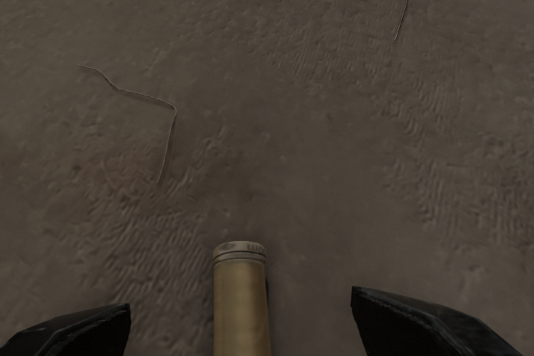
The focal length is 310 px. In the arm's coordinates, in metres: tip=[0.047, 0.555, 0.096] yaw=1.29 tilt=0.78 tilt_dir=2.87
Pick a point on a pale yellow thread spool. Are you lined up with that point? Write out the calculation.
Pale yellow thread spool: at (236, 329)
Going straight down, the gripper lands at: (239, 318)
Gap right in the image ≈ 0.000 m
Gap up in the image ≈ -0.003 m
Image right, in the arm's axes = (cos(yaw), sin(yaw)) = (cos(1.29), sin(1.29)) = (0.277, 0.961)
Image up, in the arm's axes = (-sin(yaw), cos(yaw)) = (-0.961, 0.277)
Move = gap right * image right + gap up * image up = 0.000 * (0.277, 0.961) + (-0.003) * (-0.961, 0.277) = (0.003, -0.001) m
New position = tip + move = (0.047, 0.555) + (0.003, -0.001) = (0.050, 0.554) m
Length of the move = sqrt(0.003^2 + (-0.001)^2) = 0.003 m
Lined up (within 0.02 m)? 0.003 < 0.02, so yes
